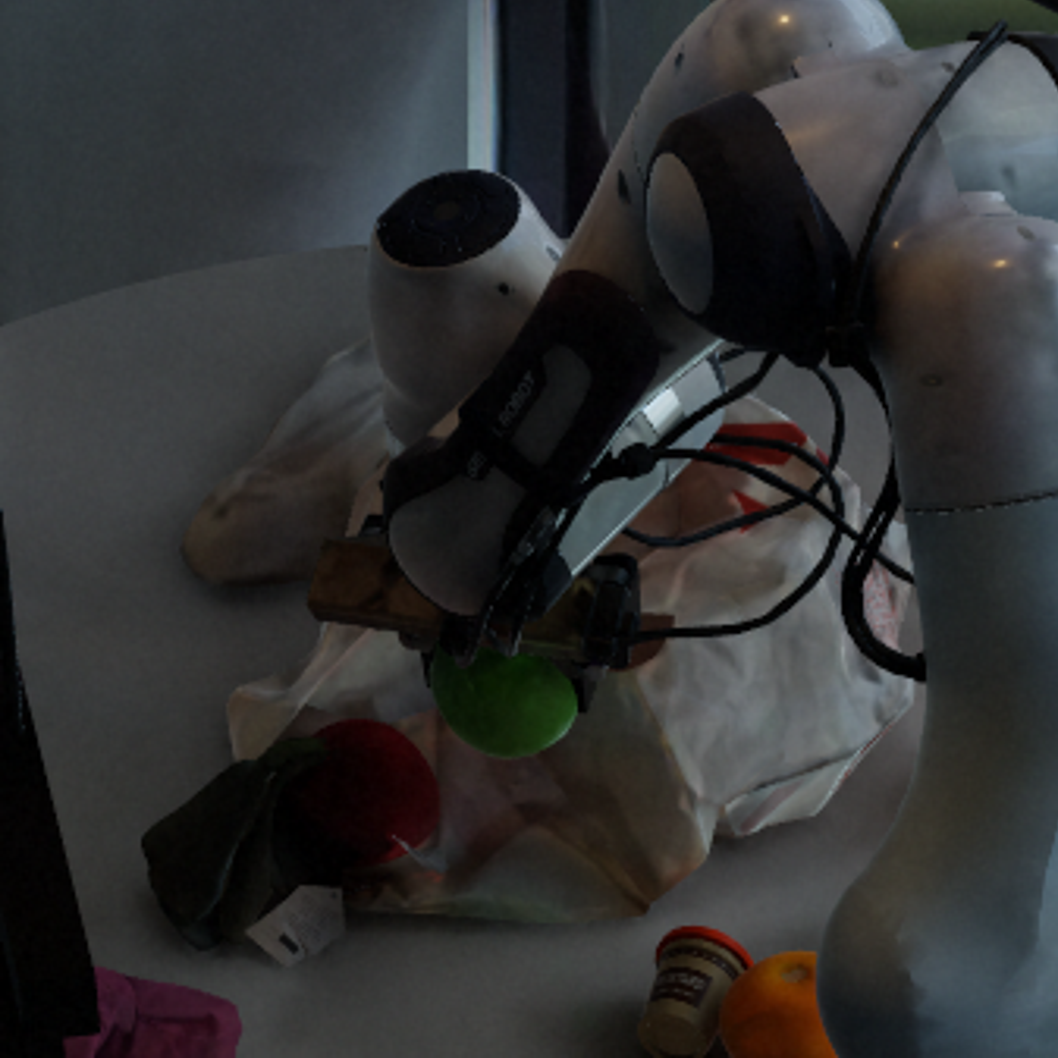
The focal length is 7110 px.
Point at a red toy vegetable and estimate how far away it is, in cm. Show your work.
Pixel: (390, 795)
Opposite edges: (172, 924), (426, 761)
Apparent span = √((426 − 172)² + (924 − 761)²) = 302 px
True span ≈ 15.2 cm
Distance from the camera = focal length × true span / apparent span = 7110 × 15.2 / 302 = 357.9 cm
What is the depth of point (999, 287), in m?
2.860
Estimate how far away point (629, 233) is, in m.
3.104
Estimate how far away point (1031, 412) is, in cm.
285.7
